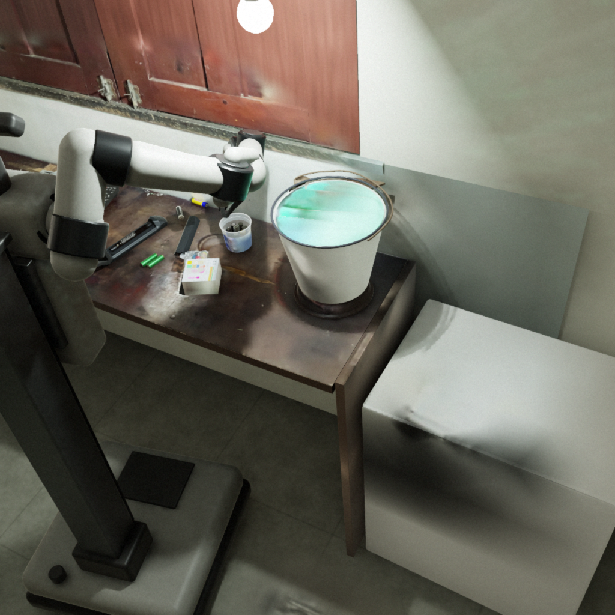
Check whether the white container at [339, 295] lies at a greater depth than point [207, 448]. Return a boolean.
False
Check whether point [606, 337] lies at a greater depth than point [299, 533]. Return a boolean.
False
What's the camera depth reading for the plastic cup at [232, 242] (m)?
The camera is 1.84 m from the plastic cup at [232, 242].
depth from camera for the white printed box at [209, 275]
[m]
1.74 m.
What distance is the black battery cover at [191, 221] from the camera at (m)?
1.95 m.
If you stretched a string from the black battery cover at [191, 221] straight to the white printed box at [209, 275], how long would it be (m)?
About 0.27 m, straight-line.
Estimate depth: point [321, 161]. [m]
It's about 1.72 m away.
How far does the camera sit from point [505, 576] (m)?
The camera is 1.78 m from point [505, 576].
